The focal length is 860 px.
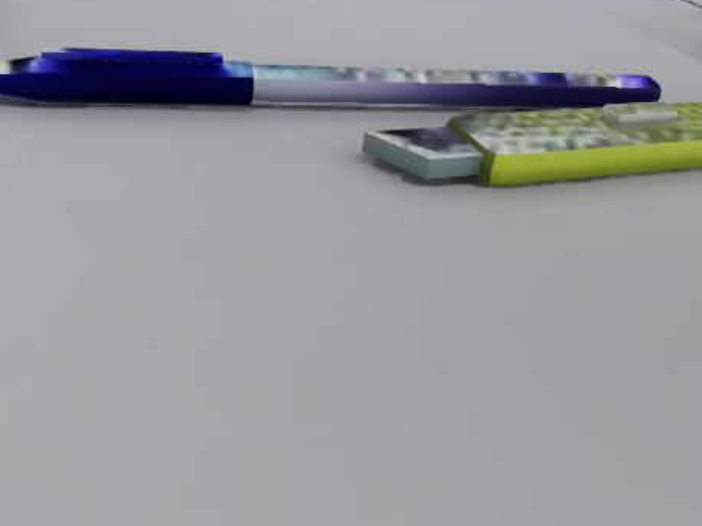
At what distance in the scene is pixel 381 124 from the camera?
0.604 feet

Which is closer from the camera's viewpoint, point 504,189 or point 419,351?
point 419,351

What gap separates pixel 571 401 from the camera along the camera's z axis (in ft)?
0.37

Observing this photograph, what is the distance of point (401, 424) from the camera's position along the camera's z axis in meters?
0.10

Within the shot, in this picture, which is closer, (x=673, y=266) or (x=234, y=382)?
(x=234, y=382)

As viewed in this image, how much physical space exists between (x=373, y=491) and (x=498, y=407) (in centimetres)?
2.3

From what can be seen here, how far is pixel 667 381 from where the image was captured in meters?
0.12

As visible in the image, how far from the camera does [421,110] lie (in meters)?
0.19

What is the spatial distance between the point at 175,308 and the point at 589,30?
0.20 meters

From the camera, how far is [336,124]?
181mm

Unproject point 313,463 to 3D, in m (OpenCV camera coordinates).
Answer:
(-0.004, 0.022, 0.097)

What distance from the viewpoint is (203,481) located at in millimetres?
92

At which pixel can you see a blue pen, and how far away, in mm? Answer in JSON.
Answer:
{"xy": [365, 81], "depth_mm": 185}

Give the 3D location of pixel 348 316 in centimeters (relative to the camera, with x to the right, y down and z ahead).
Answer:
(0.0, 0.8, 12.2)

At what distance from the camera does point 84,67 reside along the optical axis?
16.8 cm

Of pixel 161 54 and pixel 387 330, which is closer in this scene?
pixel 387 330

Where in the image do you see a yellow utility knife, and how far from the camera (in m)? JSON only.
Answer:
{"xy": [608, 141], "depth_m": 0.170}

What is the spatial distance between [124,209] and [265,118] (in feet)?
0.16

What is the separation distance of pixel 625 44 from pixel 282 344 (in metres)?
0.19
